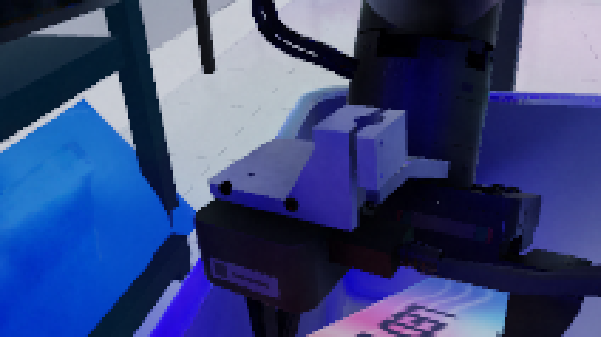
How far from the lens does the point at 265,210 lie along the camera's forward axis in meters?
0.17

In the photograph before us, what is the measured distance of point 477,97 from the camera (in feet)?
0.70

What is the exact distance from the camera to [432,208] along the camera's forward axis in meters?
0.19

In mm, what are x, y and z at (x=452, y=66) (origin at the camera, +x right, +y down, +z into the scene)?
(56, -39, 205)

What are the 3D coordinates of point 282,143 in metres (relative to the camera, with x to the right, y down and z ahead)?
(-0.007, -0.010, 0.194)

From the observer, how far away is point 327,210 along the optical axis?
14.8 cm

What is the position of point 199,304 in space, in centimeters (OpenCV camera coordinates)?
(-4.3, 5.7, 23.4)

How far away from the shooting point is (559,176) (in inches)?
15.88

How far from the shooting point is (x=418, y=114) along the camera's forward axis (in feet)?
0.67

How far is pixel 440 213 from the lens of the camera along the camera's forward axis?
0.19 meters

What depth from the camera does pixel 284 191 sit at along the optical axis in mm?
160

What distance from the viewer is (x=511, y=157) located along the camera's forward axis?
0.41m
